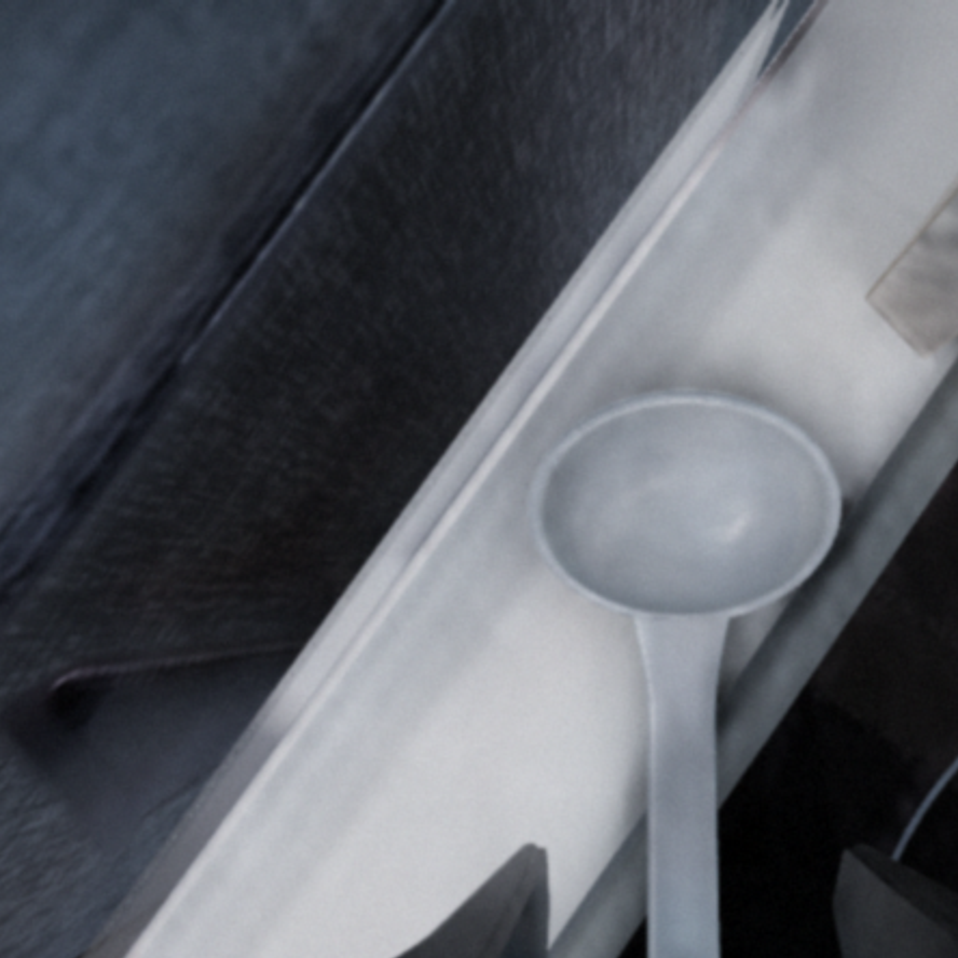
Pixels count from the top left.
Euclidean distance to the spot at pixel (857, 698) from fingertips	3.7 cm
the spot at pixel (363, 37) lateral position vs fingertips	left: 6.0 cm
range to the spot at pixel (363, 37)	20.3 cm
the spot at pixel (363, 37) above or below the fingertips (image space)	above
